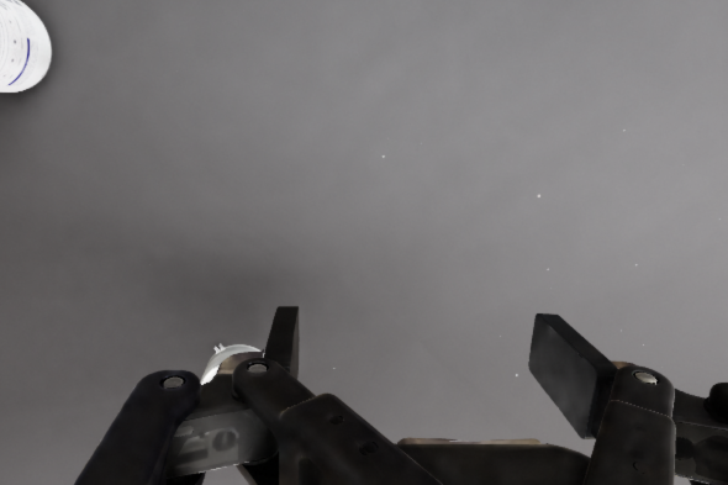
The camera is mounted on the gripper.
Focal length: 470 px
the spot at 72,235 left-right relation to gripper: left
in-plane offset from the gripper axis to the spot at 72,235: left by 21.7 cm; down by 1.6 cm
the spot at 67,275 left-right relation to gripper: left
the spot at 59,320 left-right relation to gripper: left
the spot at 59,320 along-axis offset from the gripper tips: 17.9 cm
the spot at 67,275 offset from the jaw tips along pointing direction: 18.0 cm
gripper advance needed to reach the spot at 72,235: 18.1 cm
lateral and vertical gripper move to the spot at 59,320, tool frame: left by 23.6 cm; down by 8.4 cm
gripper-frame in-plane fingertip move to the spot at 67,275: left by 22.5 cm; down by 4.8 cm
